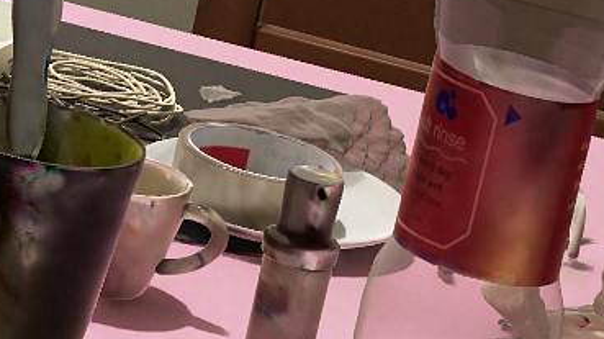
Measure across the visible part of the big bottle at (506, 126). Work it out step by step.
Actual size ≈ 7.6 cm
Edge pixels: (422, 107), (589, 145)
Size in pixels = √((589 - 422)² + (145 - 107)²) = 171 px
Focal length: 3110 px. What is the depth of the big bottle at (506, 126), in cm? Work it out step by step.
Depth = focal length · actual size / size in pixels = 3110 · 7.6 / 171 = 138.2 cm
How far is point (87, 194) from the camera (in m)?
1.25
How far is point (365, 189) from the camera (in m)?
1.65
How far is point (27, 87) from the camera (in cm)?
131.3
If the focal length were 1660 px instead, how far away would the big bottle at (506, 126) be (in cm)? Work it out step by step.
Depth = focal length · actual size / size in pixels = 1660 · 7.6 / 171 = 73.8 cm
